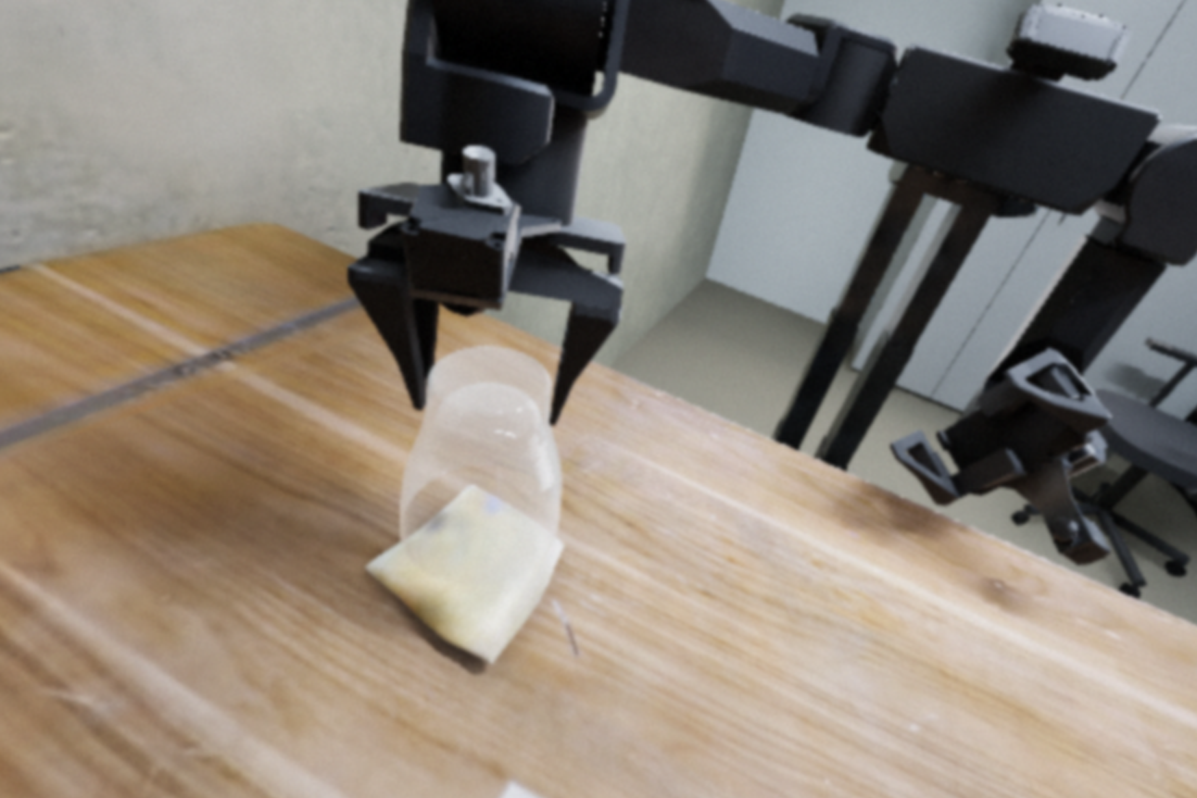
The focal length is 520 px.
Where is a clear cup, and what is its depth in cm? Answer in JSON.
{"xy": [468, 453], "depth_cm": 24.3}
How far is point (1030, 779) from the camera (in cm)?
31.2
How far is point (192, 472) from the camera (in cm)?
34.2
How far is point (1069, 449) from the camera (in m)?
0.404
